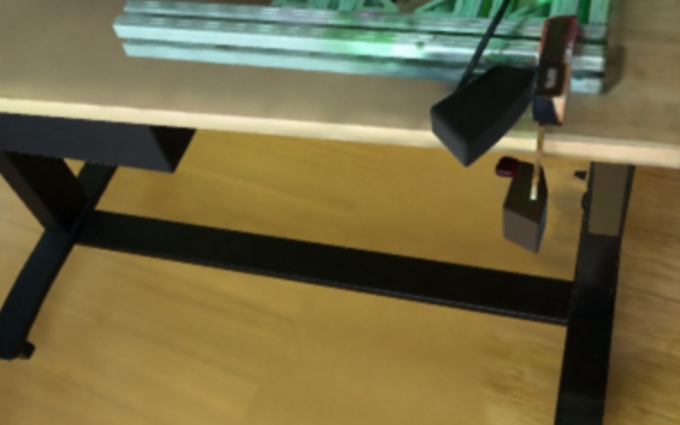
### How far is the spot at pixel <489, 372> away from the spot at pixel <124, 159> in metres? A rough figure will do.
Around 0.8 m, point to point.

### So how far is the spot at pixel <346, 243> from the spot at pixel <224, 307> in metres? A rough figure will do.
It comes to 0.3 m.

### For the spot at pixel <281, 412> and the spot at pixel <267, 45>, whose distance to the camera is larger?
It would be the spot at pixel <281, 412>.

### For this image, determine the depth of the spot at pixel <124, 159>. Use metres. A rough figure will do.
1.0 m or so.

